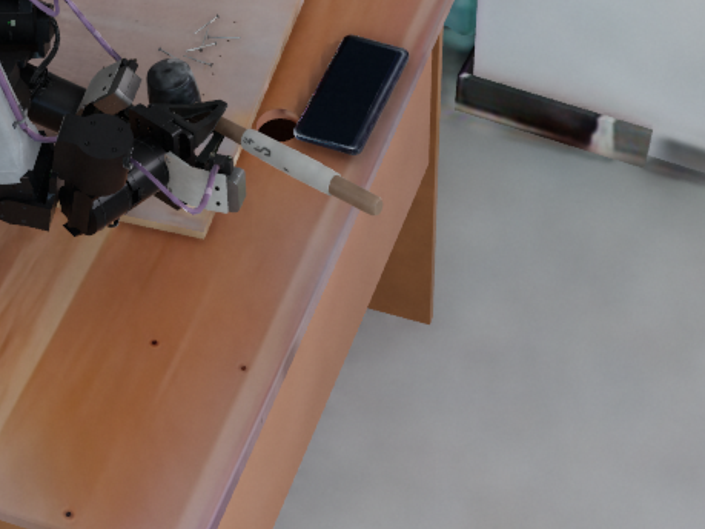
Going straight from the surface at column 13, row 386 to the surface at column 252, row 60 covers 0.50 metres.
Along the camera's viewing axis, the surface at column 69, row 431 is 1.99 metres out.
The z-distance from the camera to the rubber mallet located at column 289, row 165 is 2.01 metres.
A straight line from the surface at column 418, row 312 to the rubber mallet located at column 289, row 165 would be 0.95 metres long.
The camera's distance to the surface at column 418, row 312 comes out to 2.94 metres.
